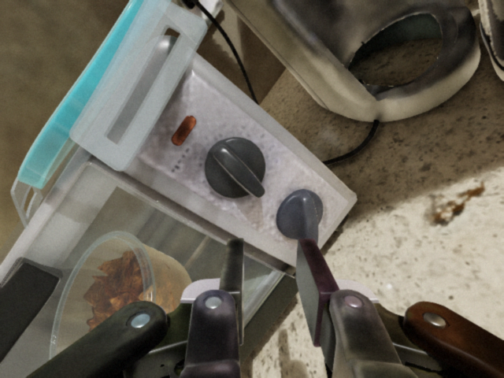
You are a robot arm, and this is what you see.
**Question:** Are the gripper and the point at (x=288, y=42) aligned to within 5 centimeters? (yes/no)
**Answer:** no

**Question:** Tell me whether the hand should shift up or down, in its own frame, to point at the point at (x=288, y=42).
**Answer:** up

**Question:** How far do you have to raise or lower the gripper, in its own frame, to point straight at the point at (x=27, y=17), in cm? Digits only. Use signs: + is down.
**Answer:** -17.6

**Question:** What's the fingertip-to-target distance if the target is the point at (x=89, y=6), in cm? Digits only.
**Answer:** 40.5

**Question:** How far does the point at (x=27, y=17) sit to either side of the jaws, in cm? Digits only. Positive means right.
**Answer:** -28.2

